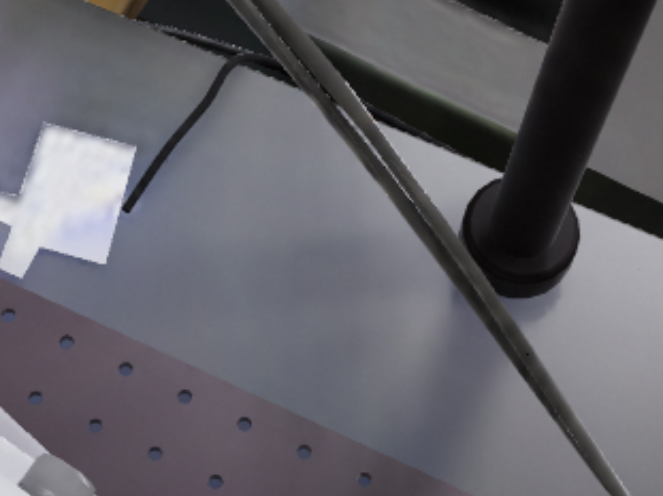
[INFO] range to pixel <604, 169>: 6 ft
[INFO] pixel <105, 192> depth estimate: 3 ft
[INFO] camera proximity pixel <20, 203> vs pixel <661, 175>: pixel <20, 203>
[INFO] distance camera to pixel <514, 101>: 6 ft
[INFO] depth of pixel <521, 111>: 6 ft
